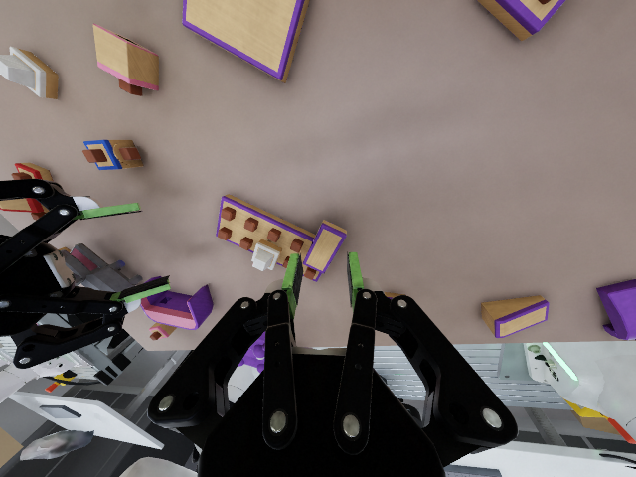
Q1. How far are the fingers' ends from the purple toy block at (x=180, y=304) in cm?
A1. Right now, the purple toy block at (x=180, y=304) is 33.6 centimetres from the gripper tips.

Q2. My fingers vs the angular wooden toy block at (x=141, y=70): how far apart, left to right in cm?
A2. The left-right offset of the angular wooden toy block at (x=141, y=70) with respect to the end effector is 18.3 centimetres left.

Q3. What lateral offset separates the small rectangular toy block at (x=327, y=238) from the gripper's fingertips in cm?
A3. The TCP must translate sideways to align with the small rectangular toy block at (x=327, y=238), by 0.3 centimetres right.

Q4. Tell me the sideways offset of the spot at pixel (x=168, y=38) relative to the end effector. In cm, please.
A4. To line the gripper up with the spot at pixel (x=168, y=38), it needs to move 15.8 centimetres left.

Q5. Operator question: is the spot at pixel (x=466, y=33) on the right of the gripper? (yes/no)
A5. yes

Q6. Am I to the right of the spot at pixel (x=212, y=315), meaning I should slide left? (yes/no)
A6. yes

